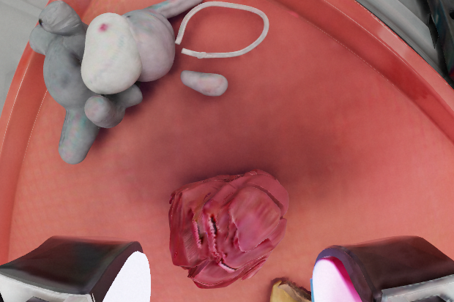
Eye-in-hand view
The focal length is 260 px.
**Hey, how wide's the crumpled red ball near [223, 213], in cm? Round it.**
5cm

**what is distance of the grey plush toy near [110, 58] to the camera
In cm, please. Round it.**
7cm

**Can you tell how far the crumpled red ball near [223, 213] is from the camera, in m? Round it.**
0.08m

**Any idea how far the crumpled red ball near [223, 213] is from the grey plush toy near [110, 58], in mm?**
62mm

